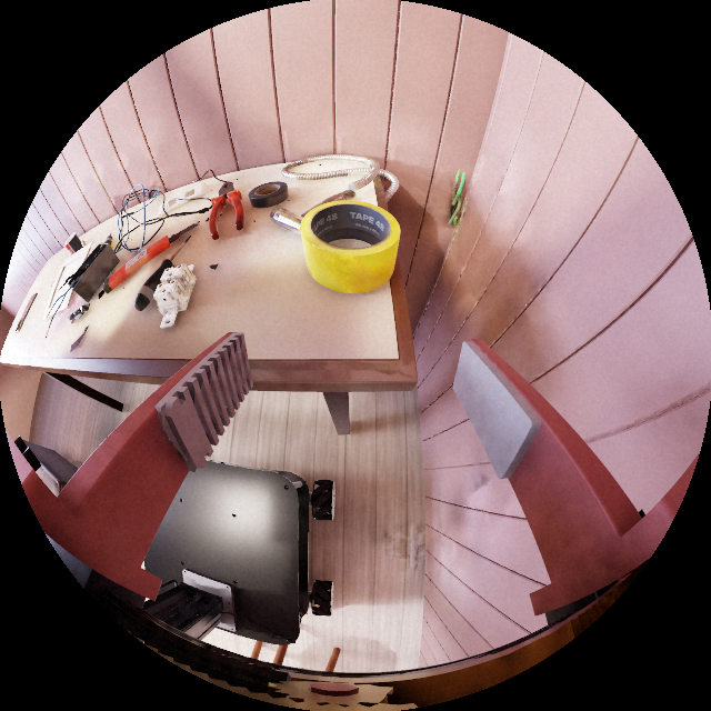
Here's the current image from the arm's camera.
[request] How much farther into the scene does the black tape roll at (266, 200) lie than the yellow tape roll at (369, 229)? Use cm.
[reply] 5.1 cm
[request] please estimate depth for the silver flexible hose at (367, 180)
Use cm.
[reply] 31.4 cm
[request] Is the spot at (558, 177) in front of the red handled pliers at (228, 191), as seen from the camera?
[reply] Yep
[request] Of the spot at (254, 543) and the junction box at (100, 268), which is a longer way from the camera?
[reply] The spot at (254, 543)
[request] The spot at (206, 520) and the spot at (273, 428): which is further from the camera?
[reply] The spot at (273, 428)
